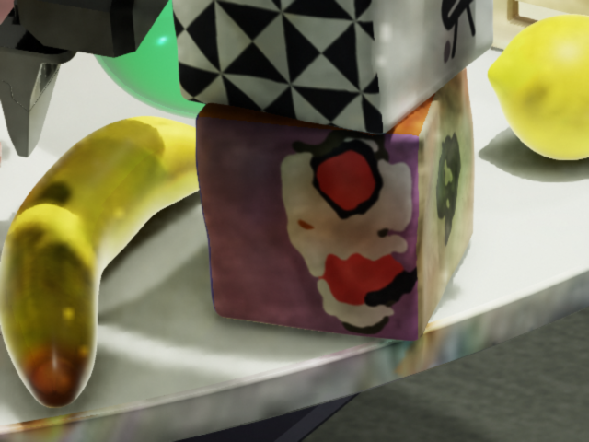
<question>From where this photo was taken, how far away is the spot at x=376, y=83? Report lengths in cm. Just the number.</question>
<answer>74.7</answer>
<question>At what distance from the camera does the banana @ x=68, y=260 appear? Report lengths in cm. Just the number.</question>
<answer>79.0</answer>
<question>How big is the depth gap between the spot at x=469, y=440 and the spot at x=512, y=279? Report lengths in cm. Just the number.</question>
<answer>126.5</answer>
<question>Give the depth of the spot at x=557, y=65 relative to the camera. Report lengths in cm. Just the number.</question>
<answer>87.6</answer>
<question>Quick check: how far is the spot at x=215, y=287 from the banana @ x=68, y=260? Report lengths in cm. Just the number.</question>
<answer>5.3</answer>
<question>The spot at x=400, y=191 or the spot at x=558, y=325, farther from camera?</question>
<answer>spot at x=558, y=325</answer>
